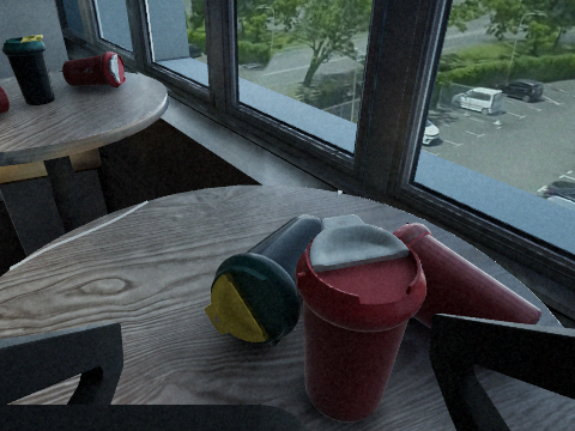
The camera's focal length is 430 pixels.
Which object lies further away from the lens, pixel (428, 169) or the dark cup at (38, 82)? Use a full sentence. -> Of pixel (428, 169) and the dark cup at (38, 82), the more distant from the viewpoint is pixel (428, 169).
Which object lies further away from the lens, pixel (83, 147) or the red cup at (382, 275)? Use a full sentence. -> Of pixel (83, 147) and the red cup at (382, 275), the more distant from the viewpoint is pixel (83, 147).
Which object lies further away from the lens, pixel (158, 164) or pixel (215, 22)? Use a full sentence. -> Of pixel (158, 164) and pixel (215, 22), the more distant from the viewpoint is pixel (158, 164).
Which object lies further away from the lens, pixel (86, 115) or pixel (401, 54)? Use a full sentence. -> Of pixel (86, 115) and pixel (401, 54), the more distant from the viewpoint is pixel (86, 115).
